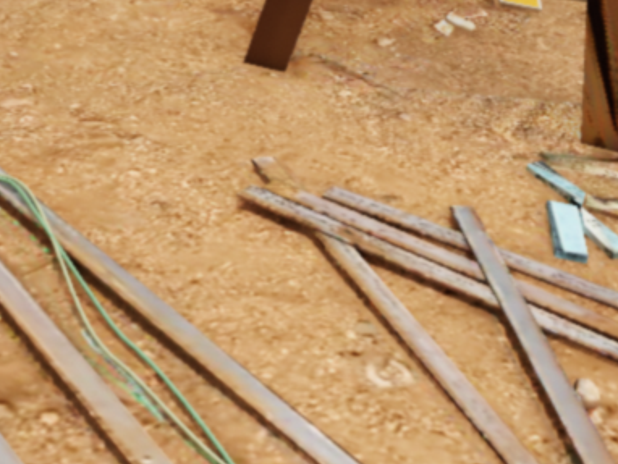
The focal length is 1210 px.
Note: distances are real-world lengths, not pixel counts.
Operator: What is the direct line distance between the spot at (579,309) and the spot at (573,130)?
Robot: Around 27.6 cm.
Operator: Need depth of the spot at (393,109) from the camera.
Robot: Around 102.2 cm.
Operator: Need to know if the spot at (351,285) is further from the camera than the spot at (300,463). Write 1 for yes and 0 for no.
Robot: 1
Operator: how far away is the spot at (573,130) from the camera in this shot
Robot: Around 103.1 cm.
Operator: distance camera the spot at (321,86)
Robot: Around 104.2 cm.
